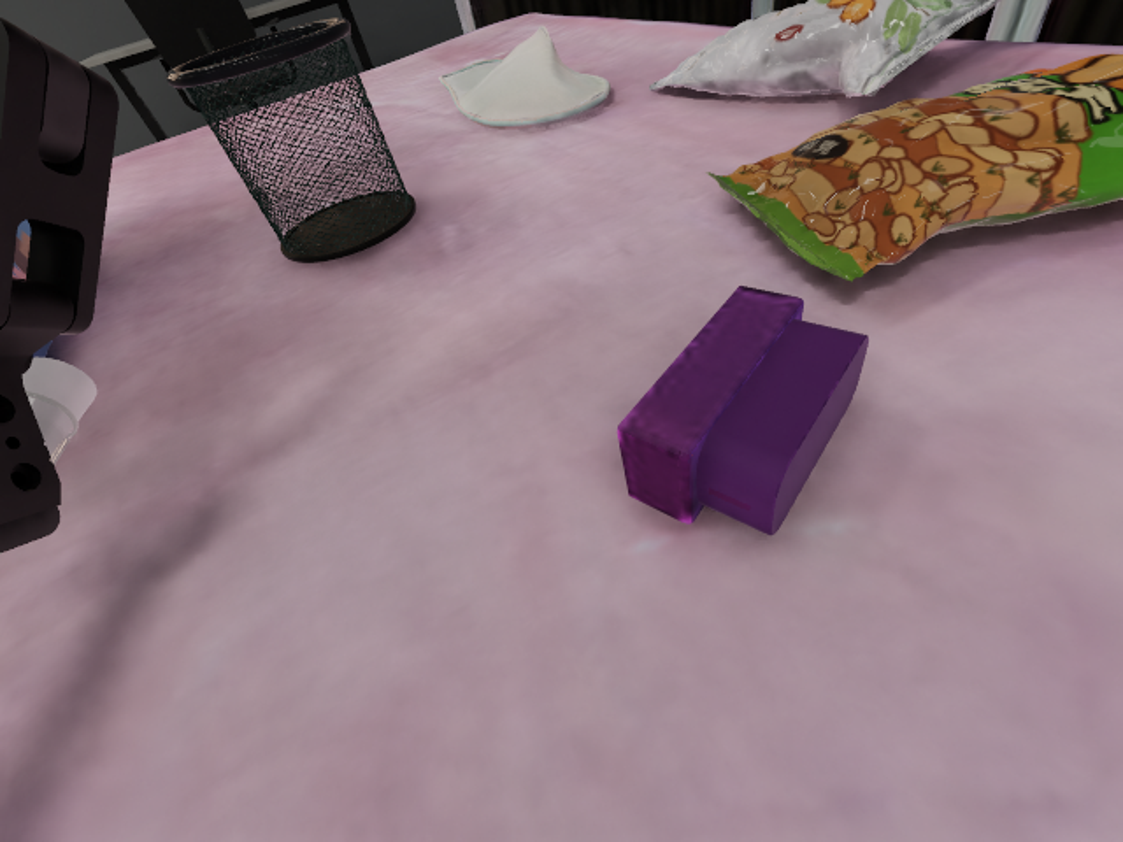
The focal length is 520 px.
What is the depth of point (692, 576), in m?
0.123
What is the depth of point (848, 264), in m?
0.169
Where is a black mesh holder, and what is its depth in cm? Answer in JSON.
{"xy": [185, 78], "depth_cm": 23.1}
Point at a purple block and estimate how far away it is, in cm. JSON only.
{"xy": [732, 378], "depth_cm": 12.6}
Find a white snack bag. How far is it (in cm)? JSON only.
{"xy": [786, 67], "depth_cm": 30.5}
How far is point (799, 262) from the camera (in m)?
0.203
